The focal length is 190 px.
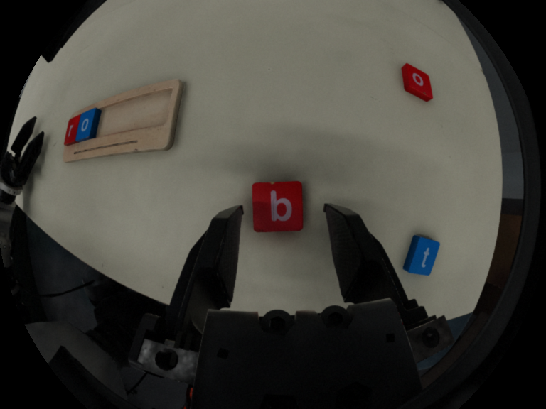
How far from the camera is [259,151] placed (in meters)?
0.13

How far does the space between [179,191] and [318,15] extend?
21.7cm

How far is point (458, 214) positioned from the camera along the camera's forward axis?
5.13 inches

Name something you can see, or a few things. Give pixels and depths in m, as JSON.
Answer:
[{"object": "wooden tray", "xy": [131, 127], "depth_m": 0.126}]

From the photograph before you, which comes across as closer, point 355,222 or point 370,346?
point 370,346

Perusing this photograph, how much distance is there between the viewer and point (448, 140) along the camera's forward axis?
0.13 metres

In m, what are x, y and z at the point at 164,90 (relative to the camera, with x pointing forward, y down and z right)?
(0.121, -0.095, -0.091)

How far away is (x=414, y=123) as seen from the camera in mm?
127

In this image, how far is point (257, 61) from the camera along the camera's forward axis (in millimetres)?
125

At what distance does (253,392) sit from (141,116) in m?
0.19

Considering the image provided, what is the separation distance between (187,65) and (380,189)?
19.5 cm

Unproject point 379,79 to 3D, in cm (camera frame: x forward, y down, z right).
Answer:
(12.5, -11.2, 9.6)

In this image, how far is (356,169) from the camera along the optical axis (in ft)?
0.42

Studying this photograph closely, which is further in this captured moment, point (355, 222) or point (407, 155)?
point (407, 155)

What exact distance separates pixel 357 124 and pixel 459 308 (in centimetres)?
26.9

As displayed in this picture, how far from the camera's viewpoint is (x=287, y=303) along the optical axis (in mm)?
134

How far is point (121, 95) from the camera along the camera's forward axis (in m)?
0.12

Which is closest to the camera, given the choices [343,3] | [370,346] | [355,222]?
[370,346]
